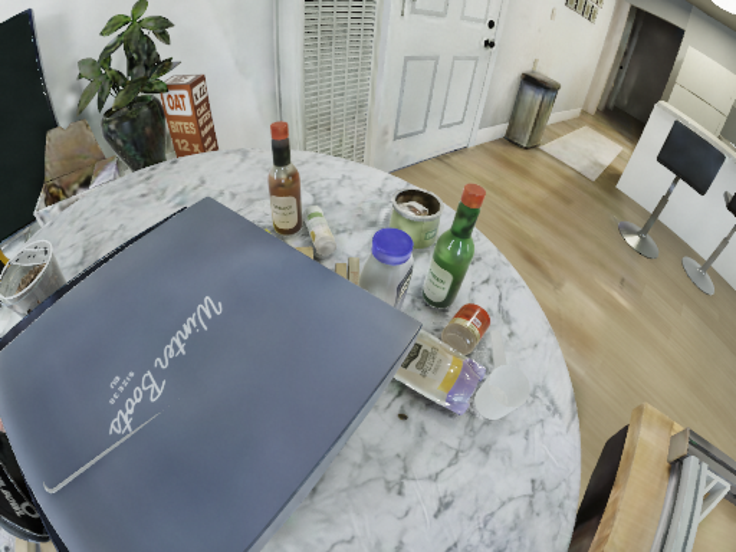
For this image, determine the depth of the white plastic scoop located at (500, 385). A rough figure will do.
Answer: 37 cm.
Where along the depth axis is the green sauce bottle located at (443, 289), counting from the camera? A rough figure will do.
Answer: It's about 42 cm away.
how far away is the small packet located at (429, 360) from the camera in this shot
A rough figure will do.
Answer: Depth: 37 cm.
distance camera point (181, 79)
A rough figure will do.
Answer: Its depth is about 64 cm.
